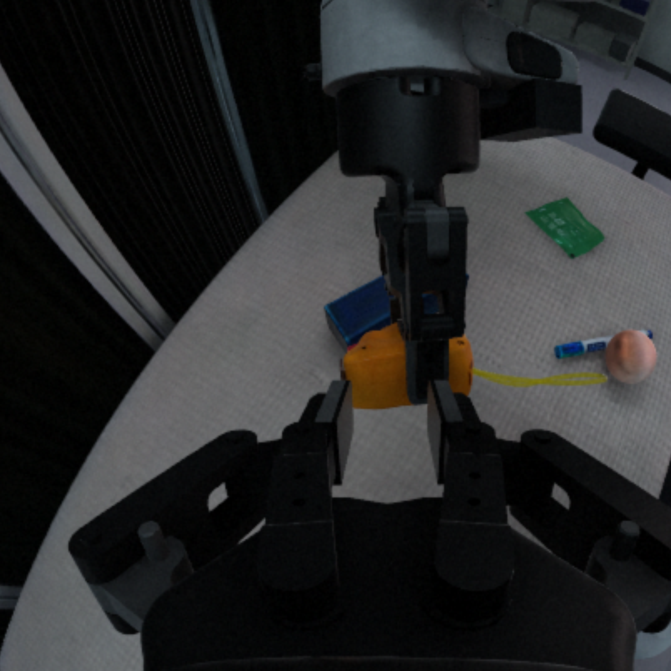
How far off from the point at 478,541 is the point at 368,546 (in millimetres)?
21

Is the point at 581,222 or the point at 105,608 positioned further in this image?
the point at 581,222

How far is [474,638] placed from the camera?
46 millimetres

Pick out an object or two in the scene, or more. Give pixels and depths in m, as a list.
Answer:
- green packet (565, 226): 0.518 m
- orange pink ball (640, 354): 0.360 m

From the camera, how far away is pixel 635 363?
0.363 m

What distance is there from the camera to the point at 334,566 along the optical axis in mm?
54

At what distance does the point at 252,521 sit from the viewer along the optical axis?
4.23 inches

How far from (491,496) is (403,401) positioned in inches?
6.32

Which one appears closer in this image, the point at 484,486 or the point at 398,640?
the point at 398,640

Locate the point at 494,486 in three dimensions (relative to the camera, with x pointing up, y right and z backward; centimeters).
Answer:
(-2.9, 3.0, -7.3)

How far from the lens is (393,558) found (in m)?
0.065

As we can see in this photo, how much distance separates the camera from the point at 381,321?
43.0cm

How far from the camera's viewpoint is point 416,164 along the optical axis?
182 millimetres

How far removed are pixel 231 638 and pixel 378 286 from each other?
419mm

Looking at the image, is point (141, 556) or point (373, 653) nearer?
point (373, 653)

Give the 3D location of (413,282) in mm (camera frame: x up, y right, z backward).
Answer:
(22, 31, -172)

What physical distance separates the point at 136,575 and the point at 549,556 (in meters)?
0.081

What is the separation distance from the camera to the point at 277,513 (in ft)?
0.233
